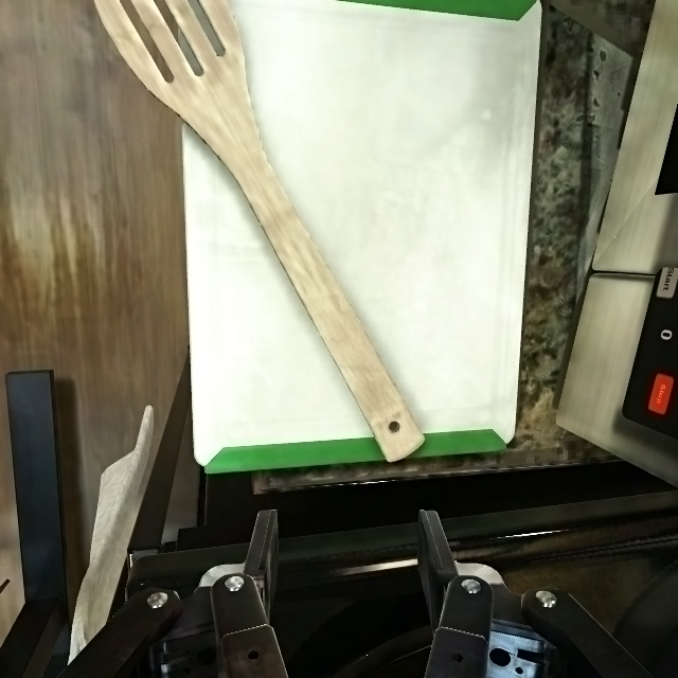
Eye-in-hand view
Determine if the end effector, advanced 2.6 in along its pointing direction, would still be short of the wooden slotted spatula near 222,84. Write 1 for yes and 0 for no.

1

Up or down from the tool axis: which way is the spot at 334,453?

Down.

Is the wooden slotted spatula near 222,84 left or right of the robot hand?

Left.

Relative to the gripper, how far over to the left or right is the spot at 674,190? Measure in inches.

6.8 in to the right.

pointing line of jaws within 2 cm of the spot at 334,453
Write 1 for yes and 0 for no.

0

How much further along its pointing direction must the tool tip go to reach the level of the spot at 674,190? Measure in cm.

12.3 cm.

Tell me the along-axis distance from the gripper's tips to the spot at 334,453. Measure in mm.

134 mm.

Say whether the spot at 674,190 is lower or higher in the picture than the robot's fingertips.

Higher.

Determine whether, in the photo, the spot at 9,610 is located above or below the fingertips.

Below.

